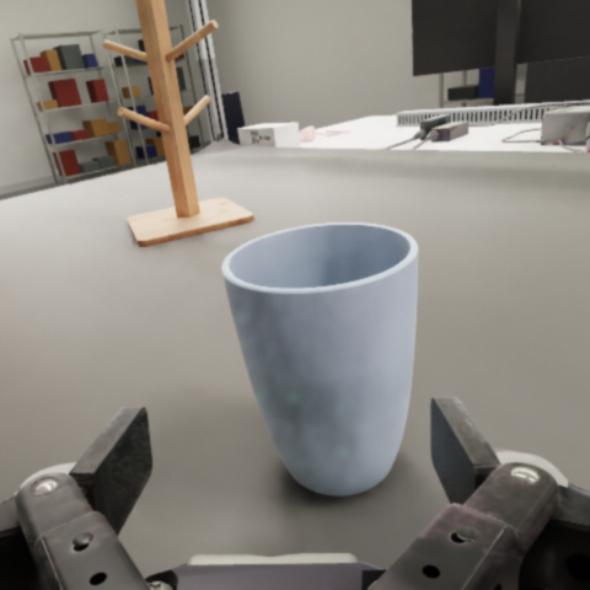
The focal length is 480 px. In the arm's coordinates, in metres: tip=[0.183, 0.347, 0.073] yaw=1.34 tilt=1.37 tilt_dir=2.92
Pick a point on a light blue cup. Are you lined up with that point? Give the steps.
Light blue cup: at (338, 375)
Spot straight below the gripper: (314, 561)
Offset right in the image ≈ 0.016 m
Offset up in the image ≈ 0.017 m
Image right, in the arm's axes = (cos(yaw), sin(yaw)) = (cos(1.34), sin(1.34)) = (0.229, 0.973)
Image up, in the arm's axes = (-sin(yaw), cos(yaw)) = (-0.973, 0.229)
Move = offset right * image right + offset up * image up = 0.016 * (0.229, 0.973) + 0.017 * (-0.973, 0.229) = (-0.013, 0.019) m
New position = tip + move = (0.183, 0.347) + (-0.013, 0.019) = (0.170, 0.366) m
Distance to move = sqrt((-0.013)^2 + 0.019^2) = 0.023 m
Lined up (within 0.02 m)? 0.023 >= 0.02, so no
